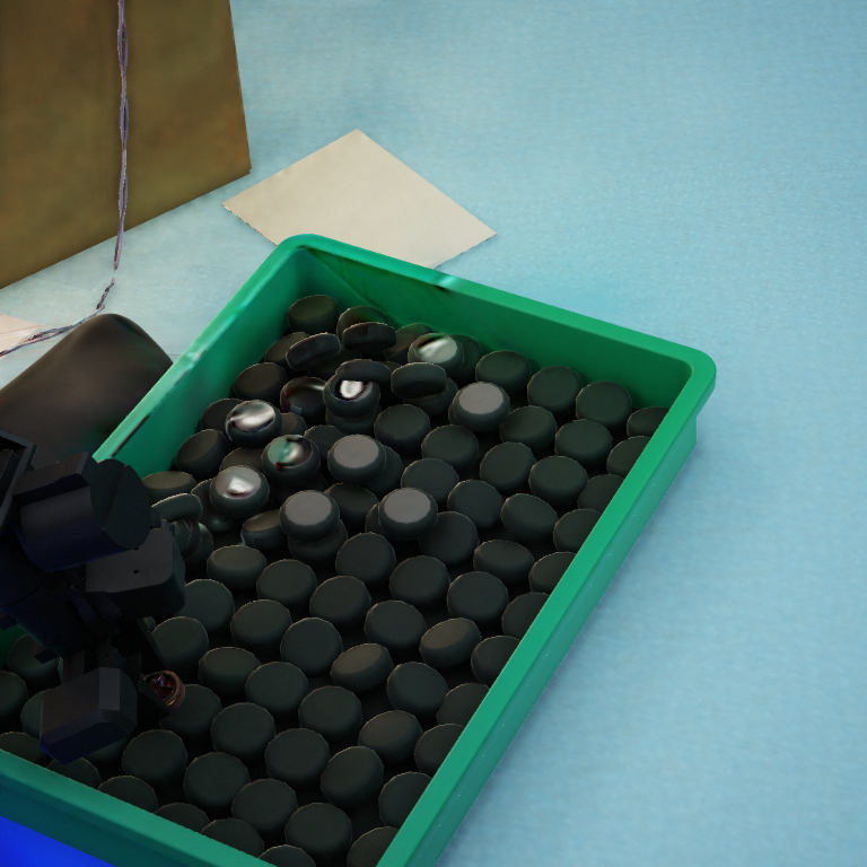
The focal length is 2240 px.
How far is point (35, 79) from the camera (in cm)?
181.7
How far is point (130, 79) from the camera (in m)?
1.872
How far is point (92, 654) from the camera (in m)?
1.438
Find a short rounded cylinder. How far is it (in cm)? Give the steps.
Pixel: (414, 507)
Edge pixels: (378, 514), (437, 514)
Size in the image = 437 - 378 = 59 px
True size: about 4.3 cm
Distance from the camera = focal length * true size / size in the image = 2240 * 4.3 / 59 = 163.3 cm
